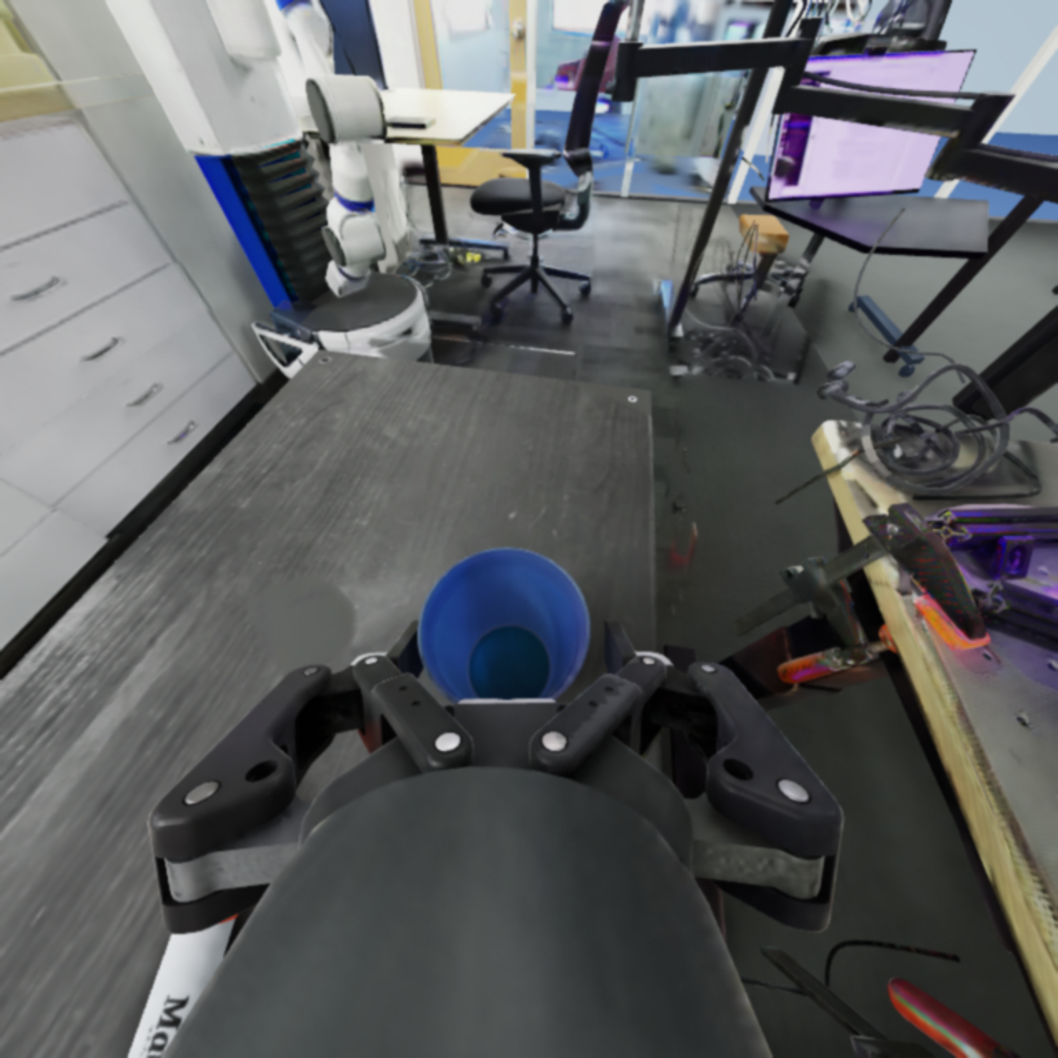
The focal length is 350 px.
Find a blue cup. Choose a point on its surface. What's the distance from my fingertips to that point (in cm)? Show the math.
Where the fingertips would meet: at (515, 631), depth ≈ 18.6 cm
Blue cup: at (517, 637), depth ≈ 23.0 cm
Ahead = object depth - fingertip depth = 23.0 - 18.6 = 4.4 cm
Right of the fingertips ≈ -0.1 cm
Down from the fingertips ≈ 1.8 cm
Straight-line distance = √(ahead² + right² + down²) = √(4.4² + (-0.1)² + 1.8²) = 4.8 cm
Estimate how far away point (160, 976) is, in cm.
13.9
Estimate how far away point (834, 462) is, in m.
0.368
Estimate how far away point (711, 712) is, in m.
0.116
